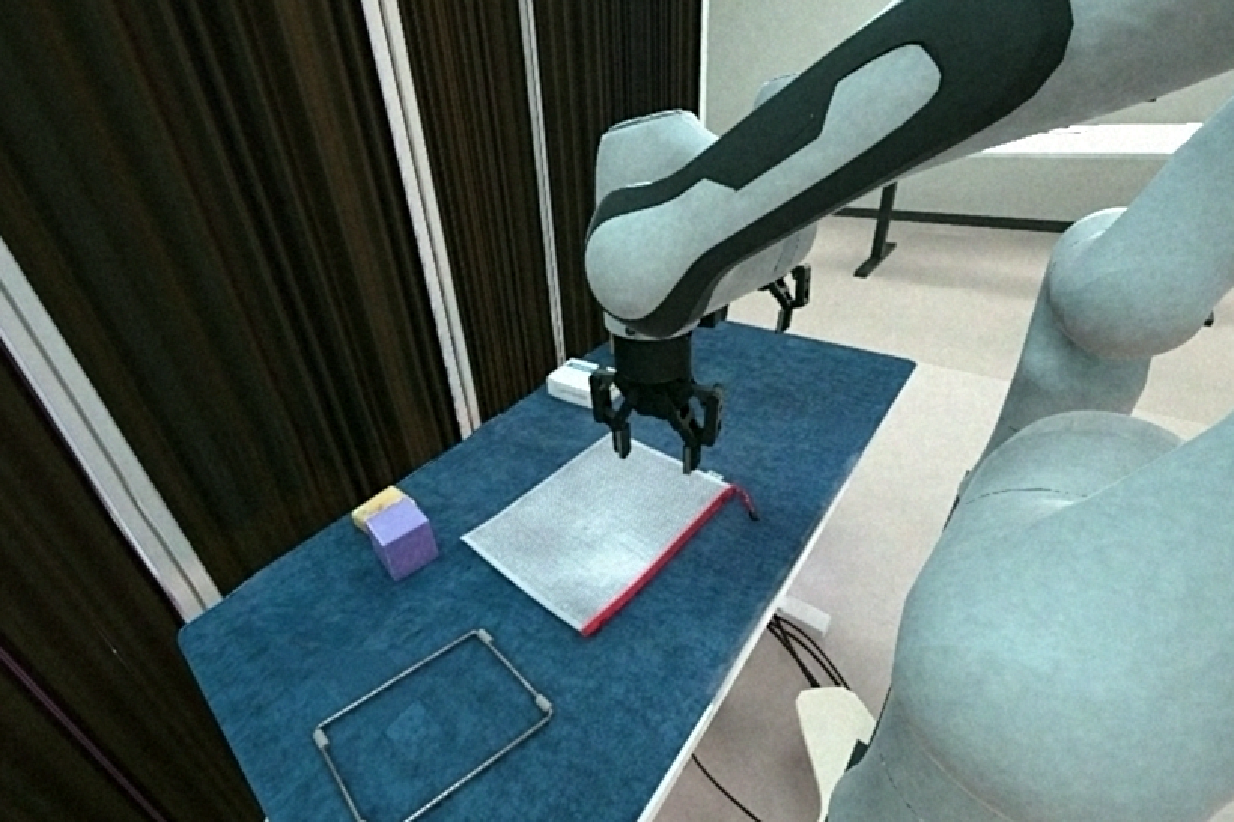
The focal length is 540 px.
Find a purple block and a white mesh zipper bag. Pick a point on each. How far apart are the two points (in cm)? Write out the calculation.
Purple block: at (408, 542), depth ≈ 75.7 cm
White mesh zipper bag: at (587, 542), depth ≈ 78.4 cm
Gap across the image ≈ 25.3 cm
Depth gap = 78.4 - 75.7 = 2.7 cm
Straight-line distance = √(gap across the image² + depth gap²) = √(25.3² + 2.7²) = 25.4 cm
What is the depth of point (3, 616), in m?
0.632
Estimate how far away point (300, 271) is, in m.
0.823
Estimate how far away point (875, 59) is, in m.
0.217
